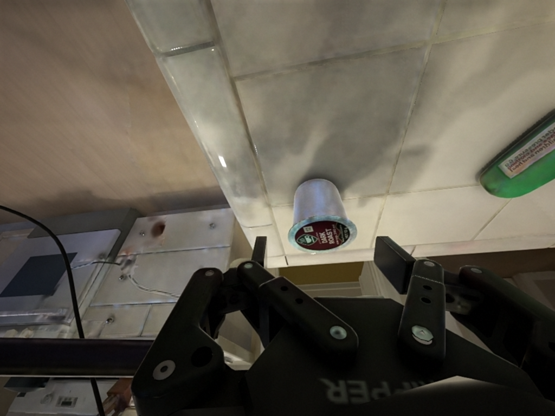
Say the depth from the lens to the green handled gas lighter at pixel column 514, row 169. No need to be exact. Approximately 6 inches.
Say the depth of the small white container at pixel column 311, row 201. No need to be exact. Approximately 6 inches.
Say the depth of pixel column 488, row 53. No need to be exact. Approximately 5 inches.
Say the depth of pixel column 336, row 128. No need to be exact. Approximately 6 inches.
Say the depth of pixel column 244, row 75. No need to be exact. Approximately 5 inches.
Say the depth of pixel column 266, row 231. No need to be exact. Approximately 9 inches.
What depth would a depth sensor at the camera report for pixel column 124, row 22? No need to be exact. Approximately 33 inches.
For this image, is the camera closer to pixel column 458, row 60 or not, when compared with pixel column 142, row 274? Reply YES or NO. YES.
